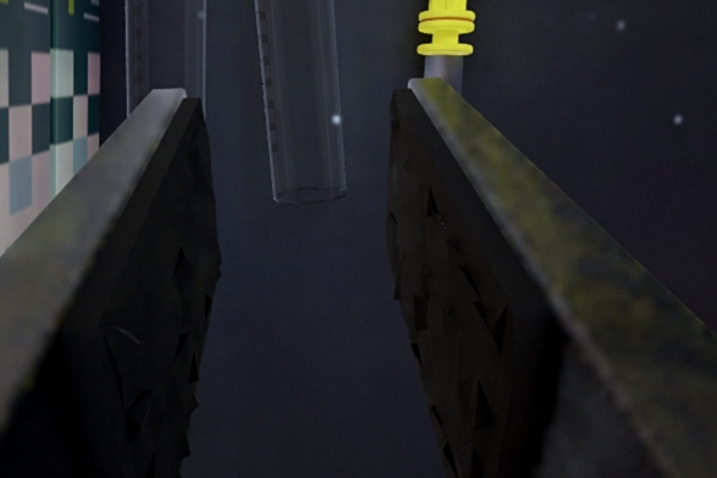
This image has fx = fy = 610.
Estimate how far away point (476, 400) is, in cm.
3.8
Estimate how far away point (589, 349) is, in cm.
2.9
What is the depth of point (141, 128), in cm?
6.0
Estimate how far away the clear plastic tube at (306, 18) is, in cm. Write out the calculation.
Physical size ≈ 1.8 cm
Opposite edges: (256, 23), (334, 16)
Size in the image = √((334 - 256)² + (23 - 16)²) = 78 px
Distance from the camera = focal length × physical size / size in the image = 610 × 1.8 / 78 = 14.1 cm
